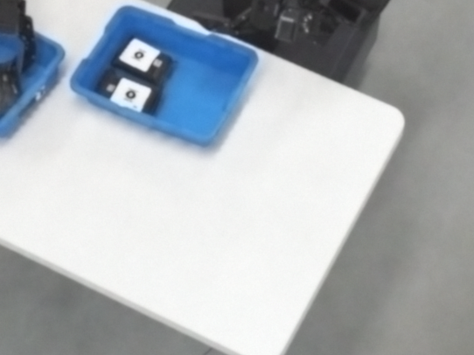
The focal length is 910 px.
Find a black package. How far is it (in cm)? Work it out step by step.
Pixel: (140, 65)
Edges: (135, 77), (152, 48)
Size in pixels = sqrt((152 - 135)^2 + (77 - 48)^2) = 34 px
Physical size ≈ 7.0 cm
Depth = focal length * physical size / size in pixels = 910 * 7.0 / 34 = 187.4 cm
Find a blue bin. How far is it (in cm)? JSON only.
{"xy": [228, 65], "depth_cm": 186.4}
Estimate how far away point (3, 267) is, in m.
2.532
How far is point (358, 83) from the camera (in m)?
2.837
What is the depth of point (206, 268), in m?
1.683
